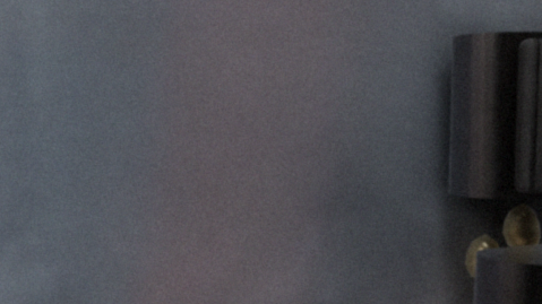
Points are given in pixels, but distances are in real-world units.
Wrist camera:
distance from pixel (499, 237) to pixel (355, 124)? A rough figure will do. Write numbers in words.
three centimetres
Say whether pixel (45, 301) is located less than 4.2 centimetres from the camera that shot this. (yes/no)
no
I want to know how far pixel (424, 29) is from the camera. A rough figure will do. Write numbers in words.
twelve centimetres
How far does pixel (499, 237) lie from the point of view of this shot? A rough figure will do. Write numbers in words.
thirteen centimetres
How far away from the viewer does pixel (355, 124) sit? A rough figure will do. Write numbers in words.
twelve centimetres
